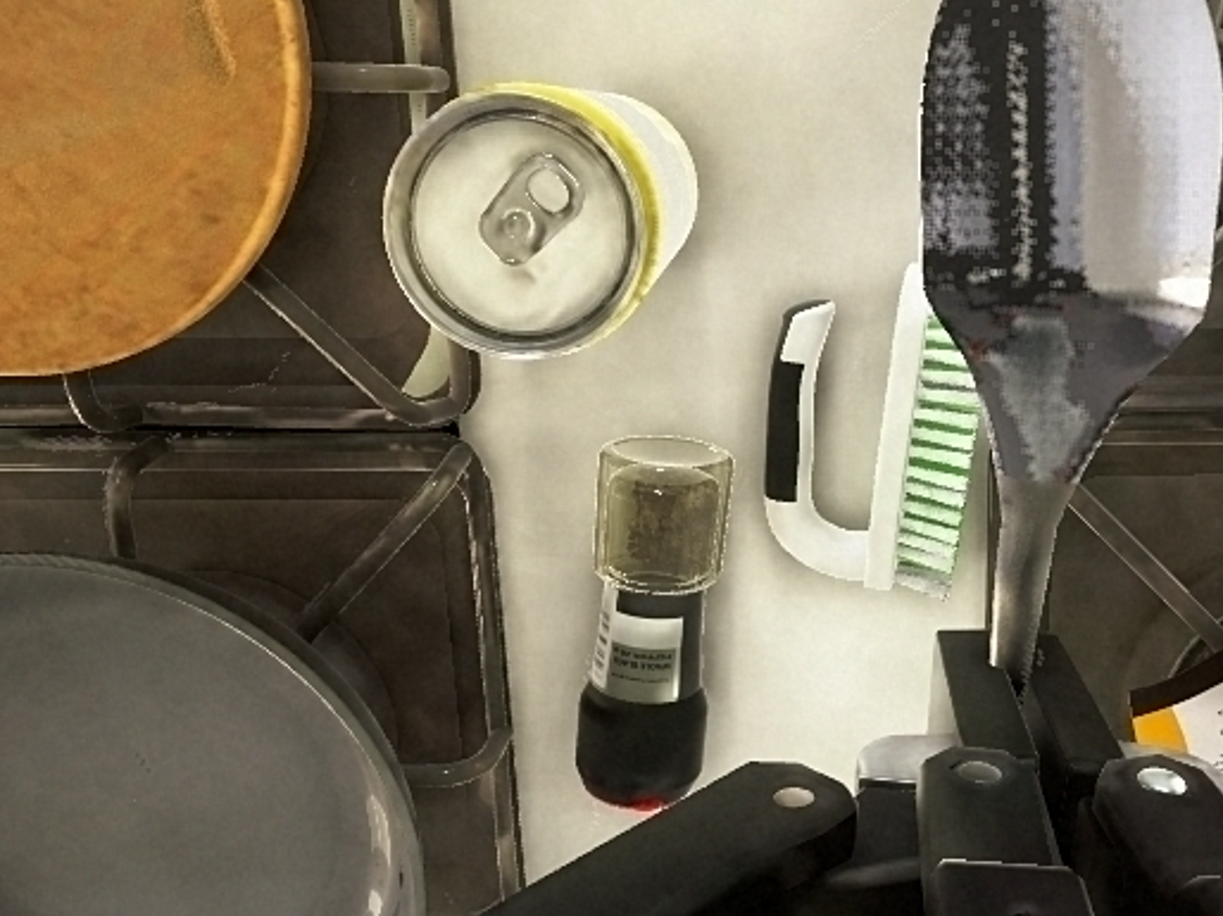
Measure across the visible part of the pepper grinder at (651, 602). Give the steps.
Physical size ≈ 12.2 cm
Edge pixels: (631, 808), (668, 435)
Size in pixels = sqrt((668 - 631)^2 + (808 - 435)^2) = 375 px
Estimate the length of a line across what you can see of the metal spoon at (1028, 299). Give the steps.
Physical size ≈ 3.2 cm
Edge pixels: (928, 299), (1208, 299)
Size in pixels = 1208 - 928 = 280 px
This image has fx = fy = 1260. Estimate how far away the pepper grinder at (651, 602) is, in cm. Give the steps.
Depth = focal length * physical size / size in pixels = 1260 * 12.2 / 375 = 41.0 cm
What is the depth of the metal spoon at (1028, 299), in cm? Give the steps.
Depth = focal length * physical size / size in pixels = 1260 * 3.2 / 280 = 14.4 cm
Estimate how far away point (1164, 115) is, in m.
0.128
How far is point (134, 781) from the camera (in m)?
0.408
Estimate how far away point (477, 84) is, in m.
0.384
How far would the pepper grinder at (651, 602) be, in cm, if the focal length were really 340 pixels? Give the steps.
Depth = focal length * physical size / size in pixels = 340 * 12.2 / 375 = 11.1 cm
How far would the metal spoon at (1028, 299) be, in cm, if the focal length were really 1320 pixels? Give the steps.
Depth = focal length * physical size / size in pixels = 1320 * 3.2 / 280 = 15.1 cm
